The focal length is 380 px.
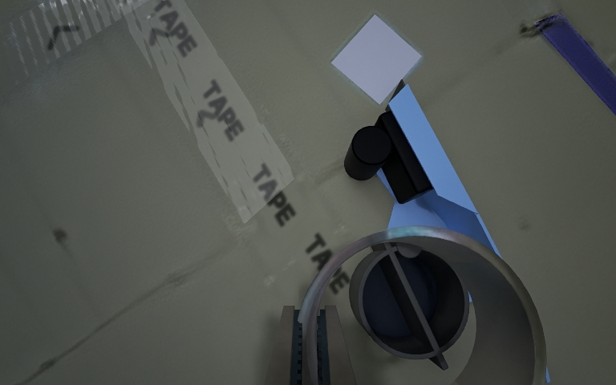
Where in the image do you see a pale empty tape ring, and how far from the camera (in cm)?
(506, 315), 15.1 cm

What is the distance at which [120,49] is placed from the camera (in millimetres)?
306

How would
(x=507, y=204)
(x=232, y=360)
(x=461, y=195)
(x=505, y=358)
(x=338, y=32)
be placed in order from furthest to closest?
(x=338, y=32) → (x=507, y=204) → (x=232, y=360) → (x=461, y=195) → (x=505, y=358)

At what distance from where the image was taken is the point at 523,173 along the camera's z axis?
291 mm

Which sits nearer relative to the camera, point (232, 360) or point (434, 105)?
point (232, 360)

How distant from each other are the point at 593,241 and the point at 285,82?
0.855 feet

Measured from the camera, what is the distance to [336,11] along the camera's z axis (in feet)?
1.028

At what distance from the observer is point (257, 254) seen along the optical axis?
10.98 inches

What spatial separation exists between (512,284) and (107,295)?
0.849 feet

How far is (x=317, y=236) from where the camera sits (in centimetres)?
28.2

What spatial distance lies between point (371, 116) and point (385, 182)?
0.053 metres

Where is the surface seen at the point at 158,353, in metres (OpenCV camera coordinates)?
(-0.104, 0.112, 0.266)

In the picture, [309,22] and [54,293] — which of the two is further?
[309,22]

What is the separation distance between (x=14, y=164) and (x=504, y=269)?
332 mm

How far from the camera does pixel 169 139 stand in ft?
0.962

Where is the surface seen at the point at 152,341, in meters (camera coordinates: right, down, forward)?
(-0.109, 0.104, 0.268)

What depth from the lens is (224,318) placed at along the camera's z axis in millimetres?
271

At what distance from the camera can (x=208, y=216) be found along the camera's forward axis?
0.283 meters
